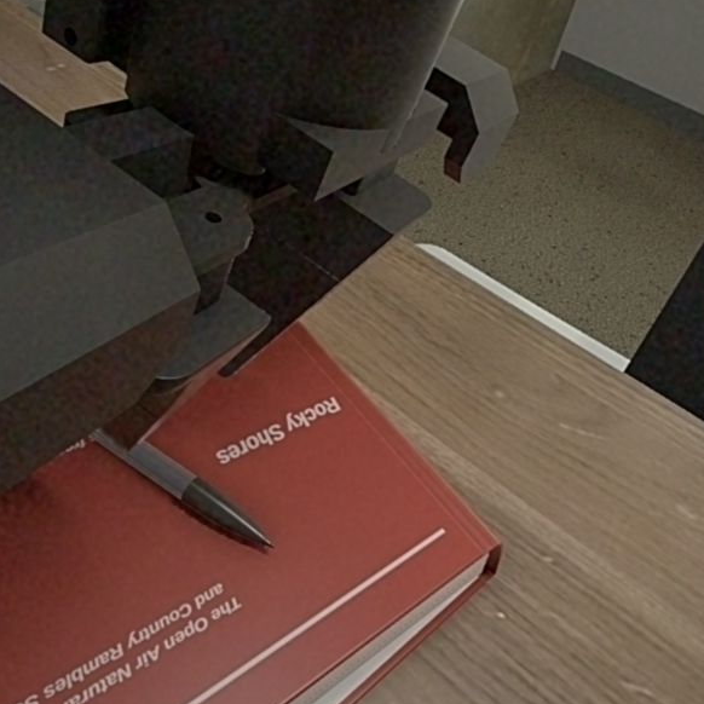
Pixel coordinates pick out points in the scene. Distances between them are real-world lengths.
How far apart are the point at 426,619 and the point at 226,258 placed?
0.585ft

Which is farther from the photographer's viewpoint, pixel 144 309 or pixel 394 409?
pixel 394 409

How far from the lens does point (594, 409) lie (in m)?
0.343

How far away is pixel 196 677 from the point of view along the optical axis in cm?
19.7

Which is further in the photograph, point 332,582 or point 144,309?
point 332,582

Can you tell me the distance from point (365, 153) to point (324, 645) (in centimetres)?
14.1

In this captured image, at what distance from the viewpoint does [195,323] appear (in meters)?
0.129

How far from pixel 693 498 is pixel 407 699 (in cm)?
15.8

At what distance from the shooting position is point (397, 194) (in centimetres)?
19.1

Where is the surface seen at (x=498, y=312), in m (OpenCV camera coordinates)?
(0.078, -0.022, 0.379)

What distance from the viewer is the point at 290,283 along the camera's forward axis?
0.194m

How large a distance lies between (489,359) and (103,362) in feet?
0.917

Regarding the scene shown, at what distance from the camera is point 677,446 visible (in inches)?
13.21

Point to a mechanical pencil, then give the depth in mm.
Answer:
(228, 517), 221 mm

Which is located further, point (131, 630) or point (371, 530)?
point (371, 530)

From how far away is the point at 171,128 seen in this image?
12.3cm

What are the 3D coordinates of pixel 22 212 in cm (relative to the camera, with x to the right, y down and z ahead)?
(-3.8, -1.7, 8.6)

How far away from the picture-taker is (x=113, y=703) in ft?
0.623
